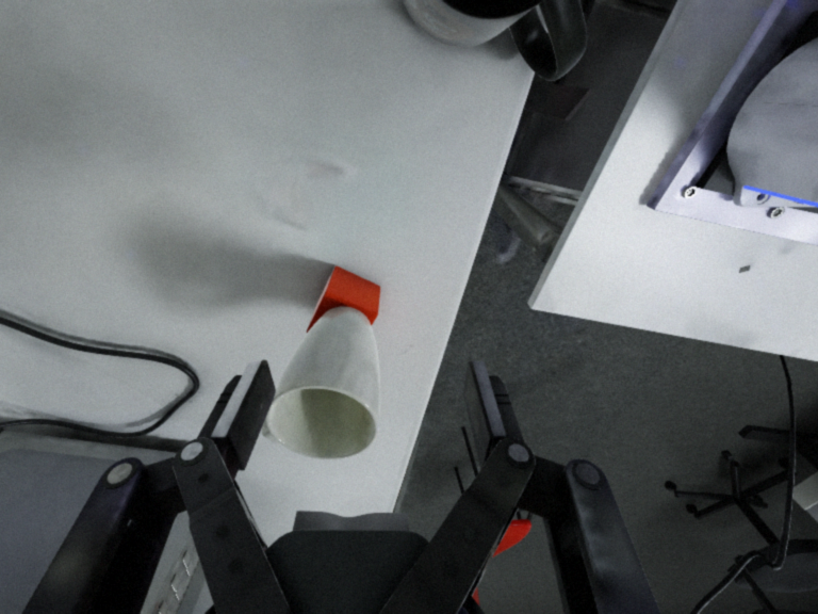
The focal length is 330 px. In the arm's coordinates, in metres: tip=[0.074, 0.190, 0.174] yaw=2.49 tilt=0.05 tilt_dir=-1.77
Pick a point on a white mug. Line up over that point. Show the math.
White mug: at (316, 425)
Spot straight below the gripper: (384, 232)
Gap right in the image ≈ -0.044 m
Gap up in the image ≈ -0.100 m
Image right, in the arm's axes = (cos(yaw), sin(yaw)) = (cos(2.49), sin(2.49)) = (-0.795, 0.606)
Image up, in the arm's axes = (-sin(yaw), cos(yaw)) = (-0.606, -0.795)
Move = gap right * image right + gap up * image up = -0.044 * (-0.795, 0.606) + (-0.100) * (-0.606, -0.795) = (0.096, 0.053) m
Goal = tip + move = (0.074, 0.190) + (0.096, 0.053) = (0.170, 0.243) m
Length of the move = sqrt(0.096^2 + 0.053^2) = 0.110 m
Lined up already (within 0.02 m)? 0.110 >= 0.02, so no
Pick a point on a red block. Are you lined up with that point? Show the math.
Red block: at (354, 294)
Spot straight below the gripper: (384, 232)
Gap right in the image ≈ -0.024 m
Gap up in the image ≈ -0.044 m
Image right, in the arm's axes = (cos(yaw), sin(yaw)) = (cos(2.49), sin(2.49)) = (-0.795, 0.606)
Image up, in the arm's axes = (-sin(yaw), cos(yaw)) = (-0.606, -0.795)
Move = gap right * image right + gap up * image up = -0.024 * (-0.795, 0.606) + (-0.044) * (-0.606, -0.795) = (0.046, 0.020) m
Goal = tip + move = (0.074, 0.190) + (0.046, 0.020) = (0.120, 0.210) m
Length of the move = sqrt(0.046^2 + 0.020^2) = 0.050 m
Lined up (within 0.02 m)? 0.050 >= 0.02, so no
